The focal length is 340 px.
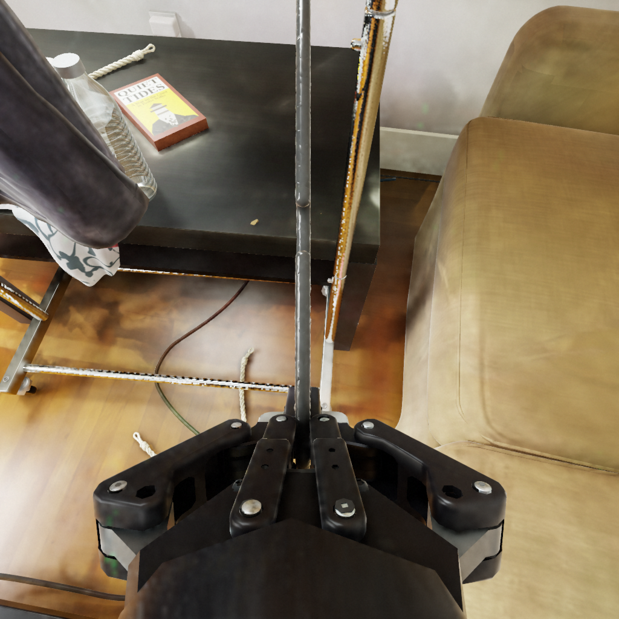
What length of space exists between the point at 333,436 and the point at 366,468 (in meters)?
0.021

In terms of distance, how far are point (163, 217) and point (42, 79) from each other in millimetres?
287

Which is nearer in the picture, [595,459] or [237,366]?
[595,459]

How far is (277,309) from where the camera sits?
98.0cm

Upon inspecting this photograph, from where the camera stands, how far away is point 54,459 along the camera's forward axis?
2.605 ft

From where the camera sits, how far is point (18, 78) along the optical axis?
0.693 feet

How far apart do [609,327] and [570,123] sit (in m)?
0.473

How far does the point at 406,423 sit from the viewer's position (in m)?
0.717

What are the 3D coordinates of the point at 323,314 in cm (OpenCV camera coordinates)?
(4.0, 1.3, 97.5)

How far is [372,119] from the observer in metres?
0.322

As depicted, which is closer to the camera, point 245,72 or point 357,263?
point 357,263

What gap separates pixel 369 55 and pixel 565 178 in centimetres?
49.3

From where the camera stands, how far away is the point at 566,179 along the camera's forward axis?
1.899ft

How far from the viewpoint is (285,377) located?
88.9 cm

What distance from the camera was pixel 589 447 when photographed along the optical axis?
15.41 inches

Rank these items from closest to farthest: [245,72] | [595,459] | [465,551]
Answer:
[465,551] → [595,459] → [245,72]

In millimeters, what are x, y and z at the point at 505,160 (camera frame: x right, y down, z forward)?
(345, -263, 607)
